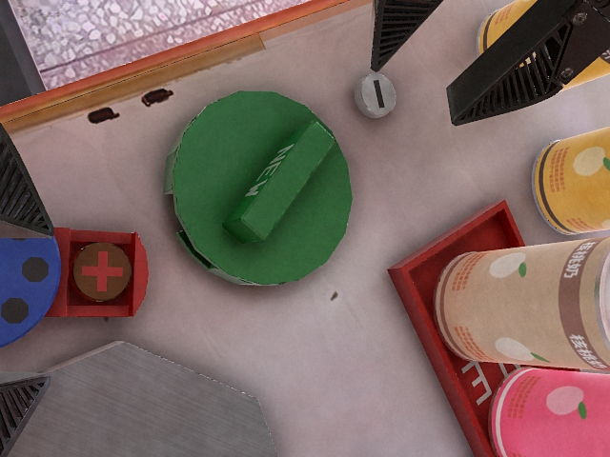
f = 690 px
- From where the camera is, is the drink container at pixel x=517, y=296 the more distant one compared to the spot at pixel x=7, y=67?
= Nope.
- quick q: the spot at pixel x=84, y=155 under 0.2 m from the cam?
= Nope.
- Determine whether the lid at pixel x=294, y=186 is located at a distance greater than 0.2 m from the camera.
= Yep.
